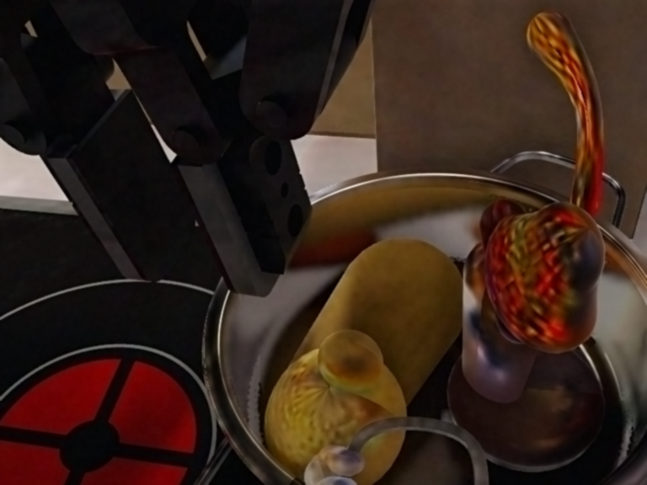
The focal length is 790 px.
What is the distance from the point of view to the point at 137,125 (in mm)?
162

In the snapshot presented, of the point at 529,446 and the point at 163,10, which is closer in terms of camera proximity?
the point at 163,10

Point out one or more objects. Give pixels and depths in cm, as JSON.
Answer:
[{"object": "yellow toy", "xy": [398, 330], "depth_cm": 16.9}]

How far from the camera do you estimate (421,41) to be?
195 mm

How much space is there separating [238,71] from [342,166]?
5.51 inches

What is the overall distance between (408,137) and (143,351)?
0.301 ft

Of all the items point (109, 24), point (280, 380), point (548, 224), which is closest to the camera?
point (109, 24)

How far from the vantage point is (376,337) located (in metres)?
0.167

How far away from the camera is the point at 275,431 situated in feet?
0.483

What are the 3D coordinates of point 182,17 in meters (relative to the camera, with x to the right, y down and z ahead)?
(-0.021, -0.033, 0.117)

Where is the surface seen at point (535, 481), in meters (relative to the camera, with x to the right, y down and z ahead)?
(0.046, 0.052, 0.171)

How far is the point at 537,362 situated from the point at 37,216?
0.159m

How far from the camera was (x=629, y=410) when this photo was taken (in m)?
0.174

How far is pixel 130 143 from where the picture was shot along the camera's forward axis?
160 millimetres

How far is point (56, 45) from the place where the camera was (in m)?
0.152

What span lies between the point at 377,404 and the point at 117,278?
0.108 m

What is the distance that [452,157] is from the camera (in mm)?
219

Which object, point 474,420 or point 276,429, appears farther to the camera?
point 474,420
